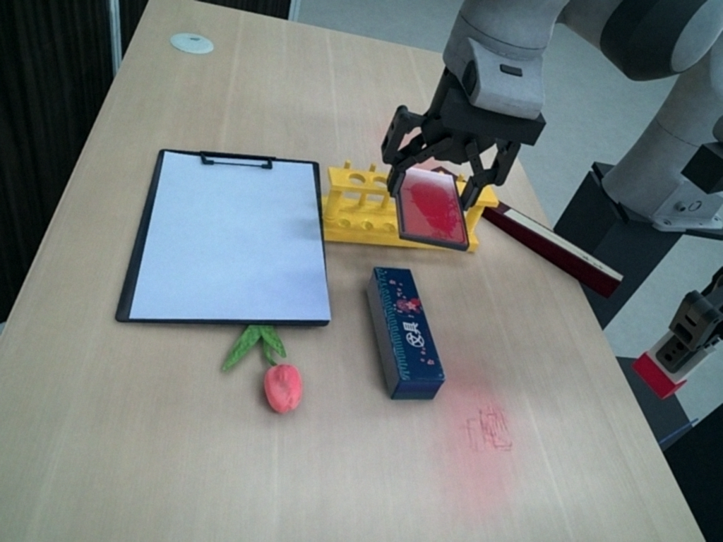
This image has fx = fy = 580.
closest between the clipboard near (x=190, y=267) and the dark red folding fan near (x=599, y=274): The clipboard
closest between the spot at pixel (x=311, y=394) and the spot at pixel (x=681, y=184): The spot at pixel (x=311, y=394)
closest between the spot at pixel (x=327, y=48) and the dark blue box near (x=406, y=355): The dark blue box near (x=406, y=355)
